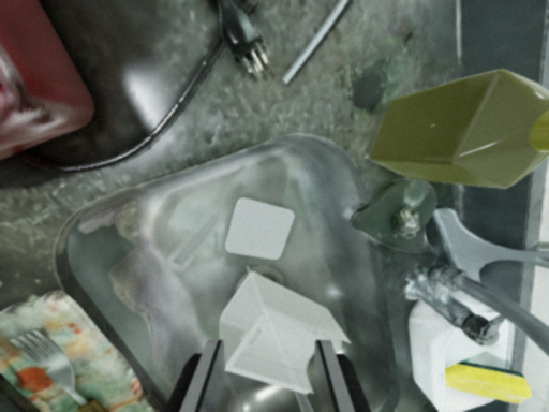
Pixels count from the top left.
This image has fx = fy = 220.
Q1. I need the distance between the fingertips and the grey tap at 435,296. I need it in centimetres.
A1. 26.8

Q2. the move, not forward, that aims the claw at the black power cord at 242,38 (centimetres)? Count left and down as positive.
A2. 2.1, -18.1

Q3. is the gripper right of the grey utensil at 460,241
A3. No

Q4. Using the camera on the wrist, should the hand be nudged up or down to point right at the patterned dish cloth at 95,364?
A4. down

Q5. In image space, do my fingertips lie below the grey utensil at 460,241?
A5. Yes

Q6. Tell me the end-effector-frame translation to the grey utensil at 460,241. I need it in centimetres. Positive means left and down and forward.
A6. -24.6, 1.4, 18.5

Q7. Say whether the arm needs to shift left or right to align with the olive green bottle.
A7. right

